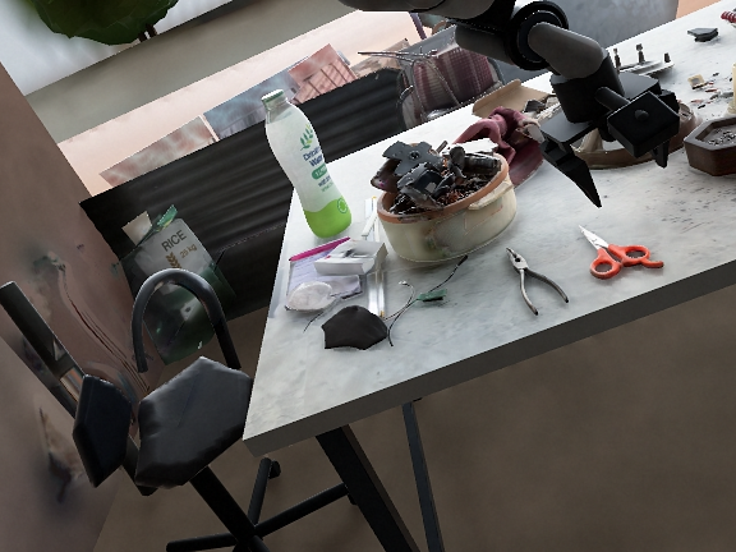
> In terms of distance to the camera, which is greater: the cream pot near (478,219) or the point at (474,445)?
point at (474,445)
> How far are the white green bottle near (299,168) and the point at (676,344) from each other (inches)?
45.7
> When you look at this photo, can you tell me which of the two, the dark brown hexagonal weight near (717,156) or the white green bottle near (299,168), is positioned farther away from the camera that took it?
white green bottle
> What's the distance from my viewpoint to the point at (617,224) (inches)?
27.3
